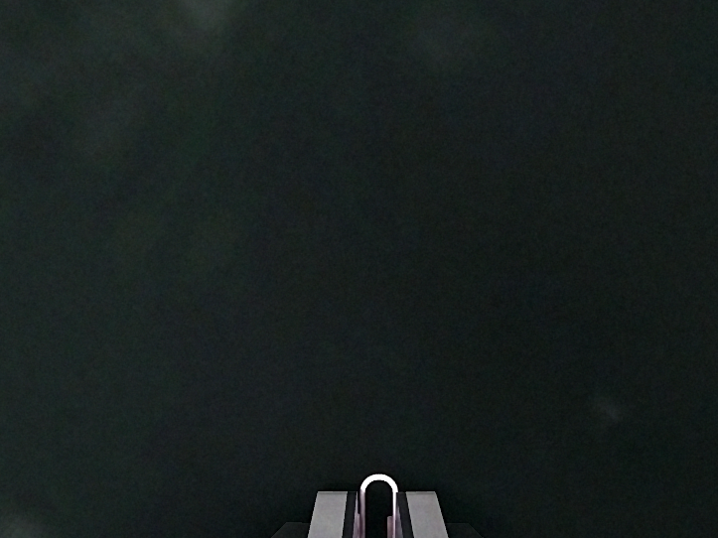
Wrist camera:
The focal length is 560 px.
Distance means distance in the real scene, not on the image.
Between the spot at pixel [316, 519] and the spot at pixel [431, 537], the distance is 0.7 inches.
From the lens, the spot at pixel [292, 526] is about 3.6 inches away.
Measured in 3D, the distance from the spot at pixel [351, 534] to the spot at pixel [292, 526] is 0.5 inches.
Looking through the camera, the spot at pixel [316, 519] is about 3.4 inches away.
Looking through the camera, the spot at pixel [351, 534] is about 3.2 inches away.
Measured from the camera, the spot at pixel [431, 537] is 3.2 inches away.
